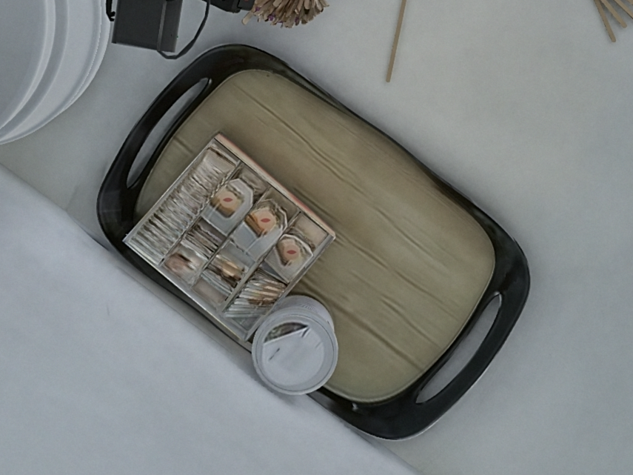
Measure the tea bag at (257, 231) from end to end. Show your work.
True size ≈ 6.4 cm
Edge pixels: (242, 252), (279, 204)
Size in the image = √((279 - 242)² + (252 - 204)²) = 61 px
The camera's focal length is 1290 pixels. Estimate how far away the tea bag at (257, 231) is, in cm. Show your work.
Distance = focal length · true size / size in the image = 1290 · 6.4 / 61 = 135.3 cm
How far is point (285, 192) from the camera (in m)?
1.389
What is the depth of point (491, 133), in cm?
141.7
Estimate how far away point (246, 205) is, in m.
1.366
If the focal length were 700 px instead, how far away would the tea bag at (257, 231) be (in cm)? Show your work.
Distance = focal length · true size / size in the image = 700 · 6.4 / 61 = 73.4 cm
